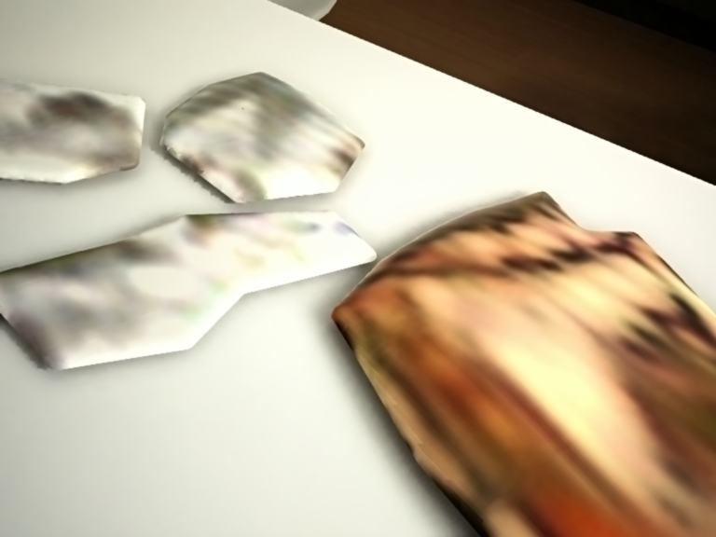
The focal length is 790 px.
Could you work out the distance between the elongated white grey slab at pixel x=172, y=288 and the flat whitish slab at pixel x=63, y=154 (mm)? Use a full sentence.
A straight line from the elongated white grey slab at pixel x=172, y=288 to the flat whitish slab at pixel x=63, y=154 would be 90 millimetres long.
Quick check: how far is pixel x=129, y=506 from the mottled white grey slab at pixel x=239, y=117 (mm)? Use a full sentence.
The distance from pixel x=129, y=506 to the mottled white grey slab at pixel x=239, y=117 is 192 millimetres.
Give the depth of the flat whitish slab at pixel x=63, y=154 relative to the camera. [mm] Use a full sentence.
From the viewpoint of this photo, the flat whitish slab at pixel x=63, y=154 is 329 millimetres away.
Tell me the distance from the viewpoint to pixel x=179, y=278. [mm] Use a full sentence.
The depth at pixel x=179, y=278 is 289 millimetres.
Quick check: how far is pixel x=144, y=52 from pixel x=68, y=488 (mm)? Use a full sentence.
The estimated distance from pixel x=68, y=488 to pixel x=144, y=52 is 253 millimetres.
